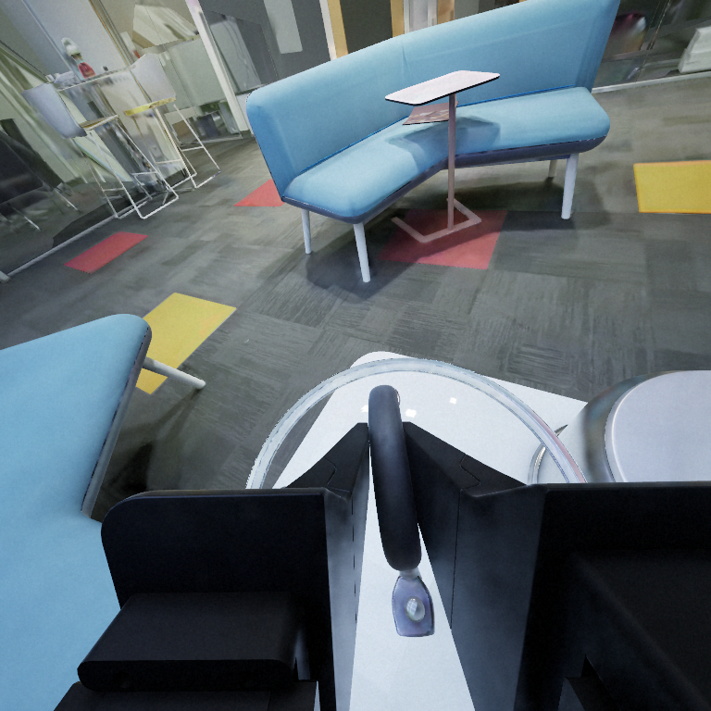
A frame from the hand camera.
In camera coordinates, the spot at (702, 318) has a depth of 97.7 cm.
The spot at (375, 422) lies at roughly 9.6 cm from the camera.
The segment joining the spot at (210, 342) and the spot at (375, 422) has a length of 154.1 cm.
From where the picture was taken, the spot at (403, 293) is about 137.8 cm away.
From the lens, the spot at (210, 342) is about 143.4 cm away.
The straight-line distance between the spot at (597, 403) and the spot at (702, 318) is 134.0 cm.
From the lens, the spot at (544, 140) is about 125.2 cm away.
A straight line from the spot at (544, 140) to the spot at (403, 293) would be 91.8 cm long.
